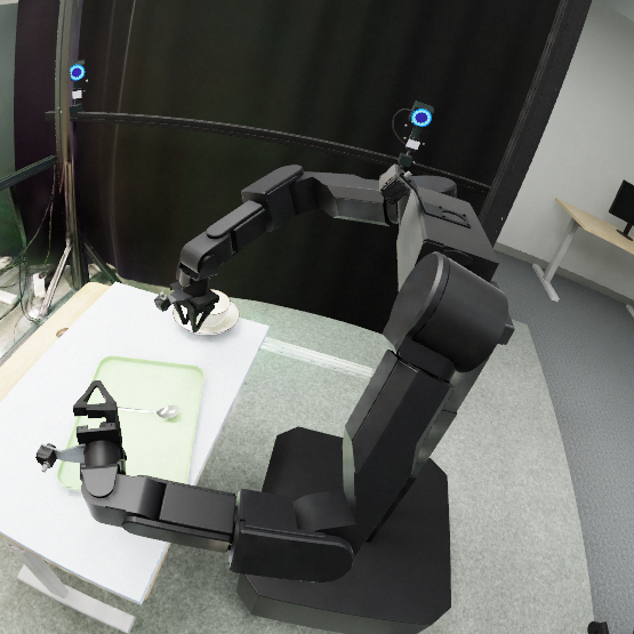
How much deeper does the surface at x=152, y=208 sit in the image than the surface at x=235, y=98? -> Around 1.0 ft deeper.
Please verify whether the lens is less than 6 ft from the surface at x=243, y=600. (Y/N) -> Y.
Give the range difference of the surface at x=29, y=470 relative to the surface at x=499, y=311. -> The gap is 0.7 ft.
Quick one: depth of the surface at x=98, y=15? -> About 5.2 ft from the camera.
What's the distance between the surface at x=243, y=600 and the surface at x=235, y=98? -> Somewhere around 6.4 ft.
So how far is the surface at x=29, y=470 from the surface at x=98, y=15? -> Around 6.8 ft.
